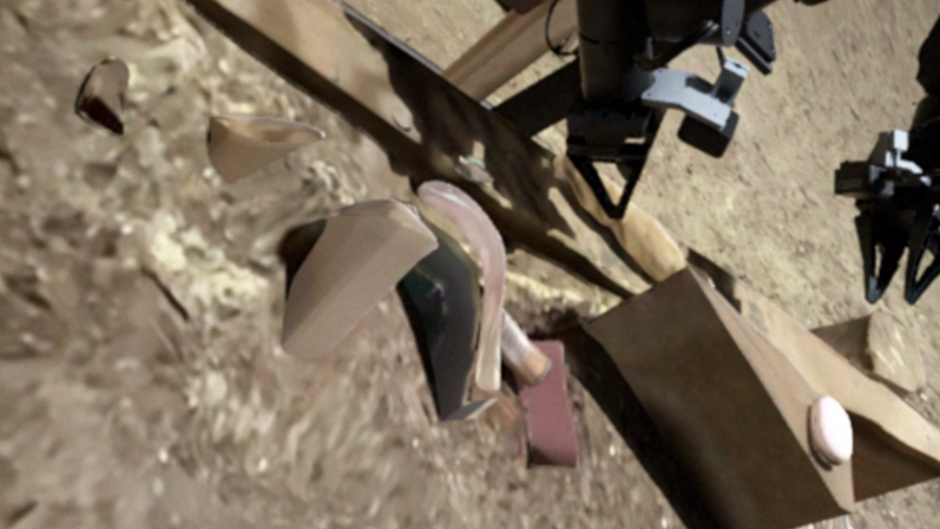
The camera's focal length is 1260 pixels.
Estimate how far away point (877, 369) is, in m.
1.562
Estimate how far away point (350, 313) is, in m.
0.840
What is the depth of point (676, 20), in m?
0.939
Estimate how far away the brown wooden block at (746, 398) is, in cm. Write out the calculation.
Physical size ≈ 13.7 cm
Edges: (670, 451), (794, 366)
Size in the image = √((794 − 670)² + (451 − 366)²) = 150 px
Depth = focal length × physical size / size in the image = 1260 × 13.7 / 150 = 115.1 cm
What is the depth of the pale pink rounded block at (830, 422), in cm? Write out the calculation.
Physical size ≈ 6.1 cm
Edges: (830, 398), (830, 464)
Size in the image = 464 − 398 = 66 px
Depth = focal length × physical size / size in the image = 1260 × 6.1 / 66 = 116.5 cm
